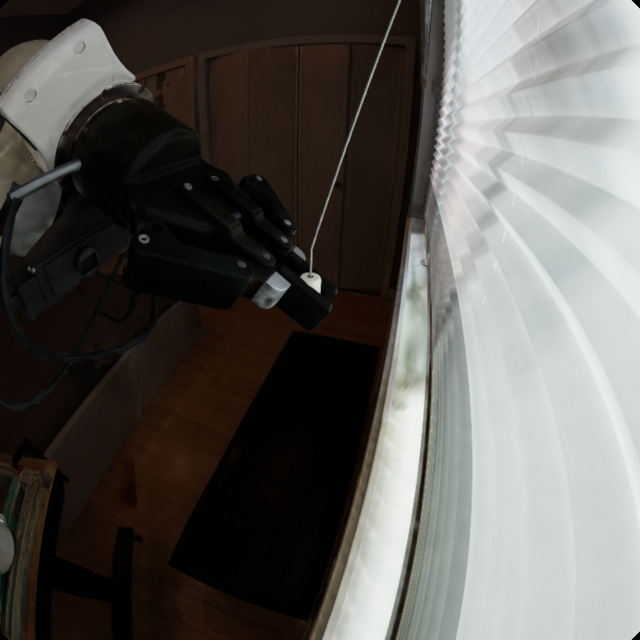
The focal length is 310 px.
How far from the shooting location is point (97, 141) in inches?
4.51

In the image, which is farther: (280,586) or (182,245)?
(280,586)

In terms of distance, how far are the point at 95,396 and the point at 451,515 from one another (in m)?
1.536

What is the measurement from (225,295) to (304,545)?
2.872ft

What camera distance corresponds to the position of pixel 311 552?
703 millimetres

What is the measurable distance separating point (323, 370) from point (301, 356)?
13.2cm

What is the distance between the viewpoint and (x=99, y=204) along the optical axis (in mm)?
135

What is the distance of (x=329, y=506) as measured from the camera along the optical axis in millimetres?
829

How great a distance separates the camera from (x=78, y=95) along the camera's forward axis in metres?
0.094

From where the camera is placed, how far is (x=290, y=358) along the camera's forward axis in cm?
135.1

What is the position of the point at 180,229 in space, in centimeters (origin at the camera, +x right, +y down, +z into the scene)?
(-6.9, -4.5, 13.8)

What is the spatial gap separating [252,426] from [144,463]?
78.4 centimetres

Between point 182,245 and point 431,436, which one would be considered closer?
point 182,245

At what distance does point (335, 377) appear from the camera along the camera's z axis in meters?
1.264

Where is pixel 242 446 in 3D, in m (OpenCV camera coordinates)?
(-0.268, 0.439, 0.987)

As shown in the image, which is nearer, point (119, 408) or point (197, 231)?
point (197, 231)

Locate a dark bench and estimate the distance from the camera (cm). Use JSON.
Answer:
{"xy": [274, 477], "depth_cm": 89.3}

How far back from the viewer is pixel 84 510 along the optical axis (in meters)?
1.004
